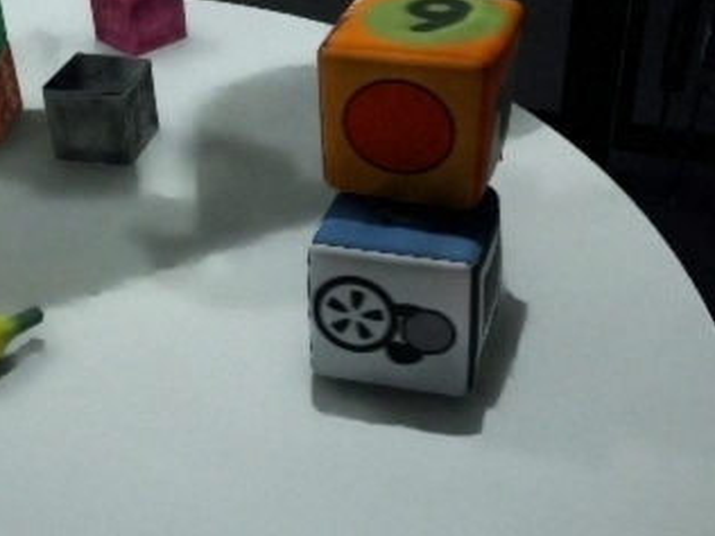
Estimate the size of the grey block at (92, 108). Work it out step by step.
Real size ≈ 7.9 cm
Endpoints: (45, 104), (158, 114)
Apparent size = √((158 - 45)² + (114 - 104)²) = 113 px
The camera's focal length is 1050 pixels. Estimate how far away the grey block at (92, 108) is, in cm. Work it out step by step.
Distance from the camera = focal length · real size / apparent size = 1050 · 7.9 / 113 = 73.4 cm
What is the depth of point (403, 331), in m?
0.481
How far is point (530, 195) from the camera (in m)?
0.651
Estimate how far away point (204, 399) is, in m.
0.504
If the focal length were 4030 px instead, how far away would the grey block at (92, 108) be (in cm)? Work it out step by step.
Distance from the camera = focal length · real size / apparent size = 4030 · 7.9 / 113 = 281.7 cm
